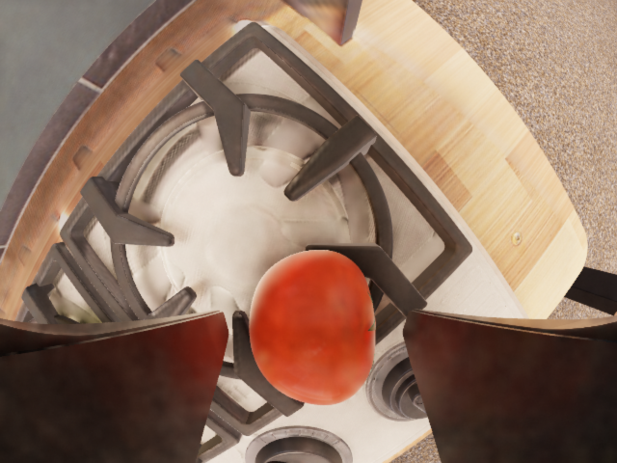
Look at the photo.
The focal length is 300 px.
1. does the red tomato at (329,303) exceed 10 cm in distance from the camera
no
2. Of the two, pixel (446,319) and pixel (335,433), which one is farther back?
Pixel (335,433) sits farther back.
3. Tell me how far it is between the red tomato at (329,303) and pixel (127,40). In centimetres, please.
About 15.5 cm, straight-line.
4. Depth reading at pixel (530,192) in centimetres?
Looks like 13.4 cm.
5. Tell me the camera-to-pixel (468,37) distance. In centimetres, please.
62.8 cm.
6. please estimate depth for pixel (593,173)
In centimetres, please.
I'd say 66.0 cm.
